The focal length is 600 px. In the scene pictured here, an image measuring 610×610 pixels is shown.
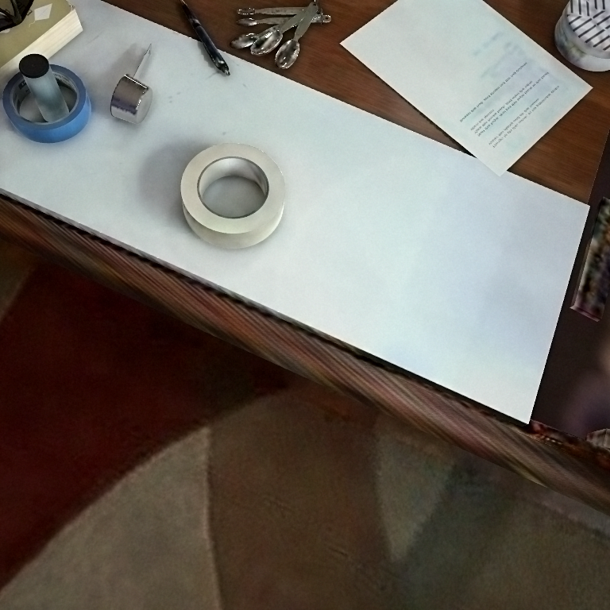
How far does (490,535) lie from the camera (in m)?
0.99

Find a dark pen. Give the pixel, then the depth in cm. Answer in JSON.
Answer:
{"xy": [209, 48], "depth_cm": 76.7}

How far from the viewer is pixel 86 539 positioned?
93.1 centimetres

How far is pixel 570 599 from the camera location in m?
0.97

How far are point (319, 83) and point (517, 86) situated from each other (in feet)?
0.88

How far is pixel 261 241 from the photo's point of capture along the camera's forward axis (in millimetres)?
690

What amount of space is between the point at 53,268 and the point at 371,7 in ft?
2.25

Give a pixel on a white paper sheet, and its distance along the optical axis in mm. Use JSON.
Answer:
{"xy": [461, 66], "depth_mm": 810}

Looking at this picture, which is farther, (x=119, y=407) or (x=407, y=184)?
(x=119, y=407)

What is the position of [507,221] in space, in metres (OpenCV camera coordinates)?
(0.245, -0.102, 0.730)

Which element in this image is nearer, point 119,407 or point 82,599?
point 82,599

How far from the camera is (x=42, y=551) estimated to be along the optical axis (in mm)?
920

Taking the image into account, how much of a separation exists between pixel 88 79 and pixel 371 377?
50.4 cm

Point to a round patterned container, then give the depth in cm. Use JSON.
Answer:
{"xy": [601, 66], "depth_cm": 82.1}

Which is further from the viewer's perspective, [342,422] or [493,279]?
[342,422]

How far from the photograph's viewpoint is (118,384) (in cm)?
101.8

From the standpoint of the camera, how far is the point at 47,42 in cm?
73.2

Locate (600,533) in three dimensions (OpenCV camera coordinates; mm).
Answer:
(499, 385, 1015)

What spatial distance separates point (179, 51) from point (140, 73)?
0.06 meters

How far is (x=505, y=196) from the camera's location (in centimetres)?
74.1
